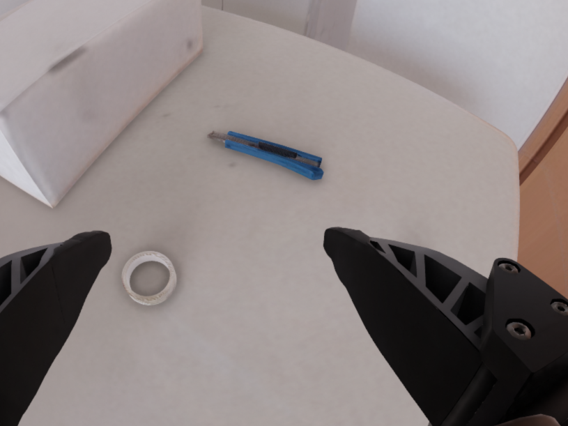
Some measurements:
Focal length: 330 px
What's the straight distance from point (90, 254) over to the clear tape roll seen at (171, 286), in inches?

Approximately 6.5 inches.

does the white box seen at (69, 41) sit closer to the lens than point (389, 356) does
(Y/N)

N.

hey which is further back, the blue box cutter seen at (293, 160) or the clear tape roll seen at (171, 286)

The blue box cutter.

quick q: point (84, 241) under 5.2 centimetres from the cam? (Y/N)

N.

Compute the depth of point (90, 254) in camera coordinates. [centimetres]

Approximately 9.2 centimetres.

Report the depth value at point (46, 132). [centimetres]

Approximately 23.1 centimetres.

